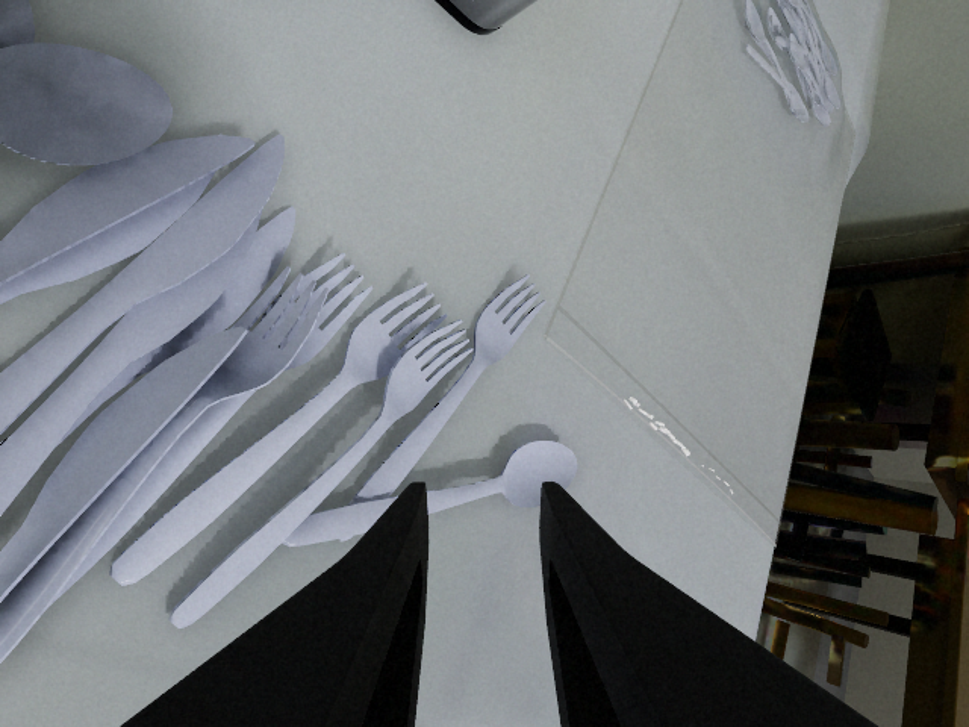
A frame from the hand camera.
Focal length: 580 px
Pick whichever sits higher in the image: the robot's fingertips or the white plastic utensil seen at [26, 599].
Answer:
In the image, the robot's fingertips appear higher than the white plastic utensil seen at [26, 599].
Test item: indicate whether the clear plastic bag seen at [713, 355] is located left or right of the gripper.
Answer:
From what I can see, right.
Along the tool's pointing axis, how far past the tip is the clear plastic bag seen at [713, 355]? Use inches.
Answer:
Around 10.6 inches to go.
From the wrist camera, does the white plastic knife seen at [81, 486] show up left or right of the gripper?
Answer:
Left, I think.
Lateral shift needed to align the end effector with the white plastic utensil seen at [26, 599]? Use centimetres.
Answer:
Roughly 11.9 centimetres left for the white plastic utensil seen at [26, 599].
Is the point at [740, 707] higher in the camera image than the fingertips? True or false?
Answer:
False.
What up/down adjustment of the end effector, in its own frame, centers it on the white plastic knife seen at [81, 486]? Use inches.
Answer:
In the gripper's own frame, the vertical correction needed to align with the white plastic knife seen at [81, 486] is 1.0 inches down.
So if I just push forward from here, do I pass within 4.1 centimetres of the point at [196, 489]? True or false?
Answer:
false
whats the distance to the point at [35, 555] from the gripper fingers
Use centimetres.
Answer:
The fingertips are 12.3 centimetres from the point at [35, 555].
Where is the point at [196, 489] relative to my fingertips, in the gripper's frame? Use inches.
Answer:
The fingertips will meet the point at [196, 489] after a gripper-frame move of 3.5 inches left, 1.6 inches down and 2.2 inches forward.
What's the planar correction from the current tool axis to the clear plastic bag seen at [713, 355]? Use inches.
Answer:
To line the gripper up with the clear plastic bag seen at [713, 355] in its own frame, it should move 6.5 inches right and 4.0 inches down.
